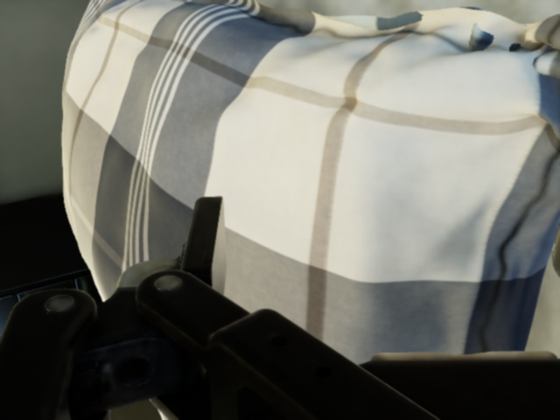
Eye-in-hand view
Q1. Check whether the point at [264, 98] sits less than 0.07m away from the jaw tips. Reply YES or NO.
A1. NO

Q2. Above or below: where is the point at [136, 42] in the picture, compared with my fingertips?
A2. In the picture, the point at [136, 42] is above the fingertips.

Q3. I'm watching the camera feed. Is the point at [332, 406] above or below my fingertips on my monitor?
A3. The point at [332, 406] appears below the fingertips in the frame.

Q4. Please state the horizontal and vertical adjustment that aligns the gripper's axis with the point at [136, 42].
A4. Shift 0.126m to the left and 0.021m down.

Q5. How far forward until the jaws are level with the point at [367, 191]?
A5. About 0.079m along the axis.

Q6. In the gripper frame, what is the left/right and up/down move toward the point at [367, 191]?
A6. The gripper should go 0.009m to the right and 0.032m down.

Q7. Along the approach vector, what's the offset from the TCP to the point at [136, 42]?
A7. Looks like 0.315m.

